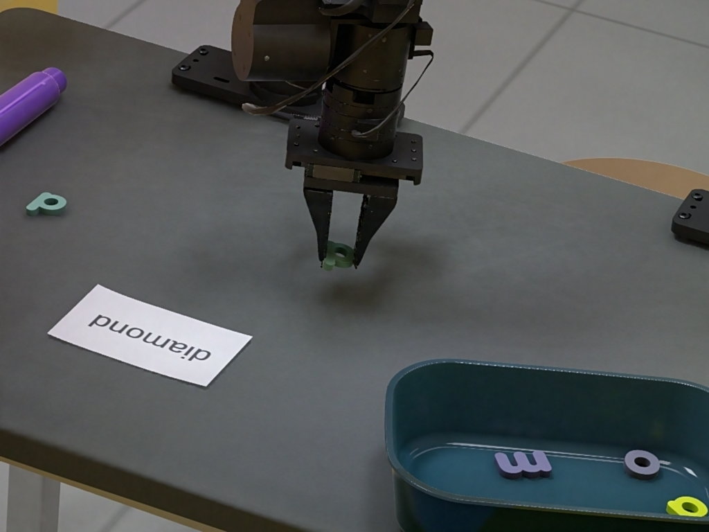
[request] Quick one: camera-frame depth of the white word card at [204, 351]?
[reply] 6.3 ft
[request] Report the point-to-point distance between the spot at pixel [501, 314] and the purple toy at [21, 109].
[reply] 1.5 ft
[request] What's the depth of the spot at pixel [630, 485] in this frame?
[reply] 6.0 ft
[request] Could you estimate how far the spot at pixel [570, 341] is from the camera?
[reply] 6.5 ft
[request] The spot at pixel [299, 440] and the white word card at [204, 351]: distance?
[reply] 0.4 ft
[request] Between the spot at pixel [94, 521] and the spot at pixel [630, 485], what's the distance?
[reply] 4.1 ft
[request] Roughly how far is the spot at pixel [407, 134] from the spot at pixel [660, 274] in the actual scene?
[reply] 0.9 ft
